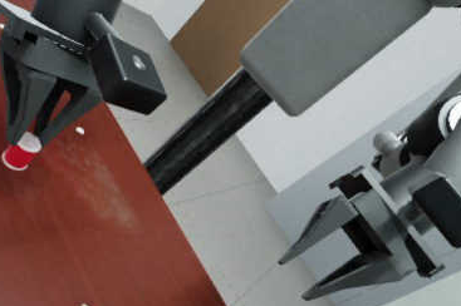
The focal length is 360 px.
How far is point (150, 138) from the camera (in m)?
2.184
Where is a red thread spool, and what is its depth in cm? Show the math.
Position in the image: (20, 156)
Edge pixels: (8, 167), (34, 136)
Span in pixels = √((34 - 8)² + (167 - 136)²) = 40 px
Actual span ≈ 3.5 cm
Distance from the camera = focal length × actual span / span in pixels = 360 × 3.5 / 40 = 31.5 cm
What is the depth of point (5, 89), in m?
0.291
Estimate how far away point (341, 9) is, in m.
0.588
